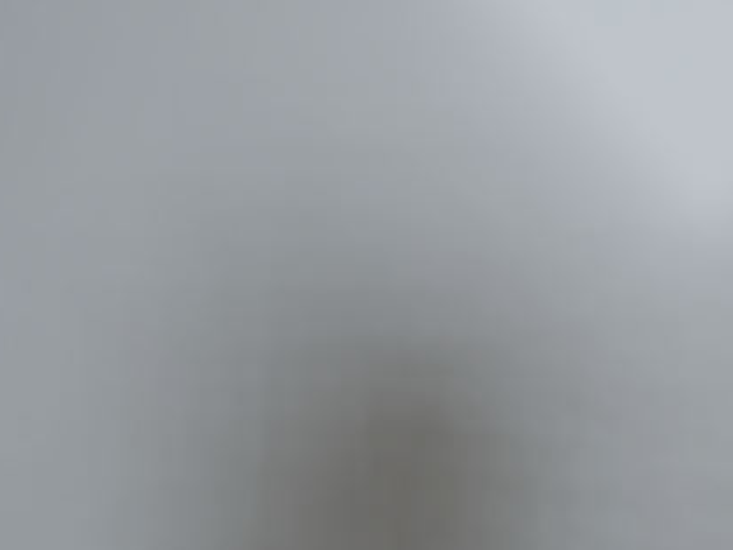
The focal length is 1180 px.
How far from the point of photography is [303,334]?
0.147m

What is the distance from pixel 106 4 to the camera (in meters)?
0.149

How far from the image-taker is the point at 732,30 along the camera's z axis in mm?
138

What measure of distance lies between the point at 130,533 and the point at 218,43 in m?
0.061

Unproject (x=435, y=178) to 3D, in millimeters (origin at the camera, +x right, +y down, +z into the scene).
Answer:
(9, -12, 144)

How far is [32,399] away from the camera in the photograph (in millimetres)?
153

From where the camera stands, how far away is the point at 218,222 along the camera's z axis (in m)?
0.148

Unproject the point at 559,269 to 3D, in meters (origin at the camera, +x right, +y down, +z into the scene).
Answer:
(0.024, -0.001, 0.142)

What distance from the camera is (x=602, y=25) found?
140 mm

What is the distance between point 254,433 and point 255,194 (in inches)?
1.16

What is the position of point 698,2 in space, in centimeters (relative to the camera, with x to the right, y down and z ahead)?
(3.9, -3.2, 13.8)

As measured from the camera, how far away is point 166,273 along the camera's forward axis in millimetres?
150

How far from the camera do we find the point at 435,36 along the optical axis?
0.143m

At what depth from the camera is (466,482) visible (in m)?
0.145

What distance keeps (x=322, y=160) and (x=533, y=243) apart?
0.090 ft
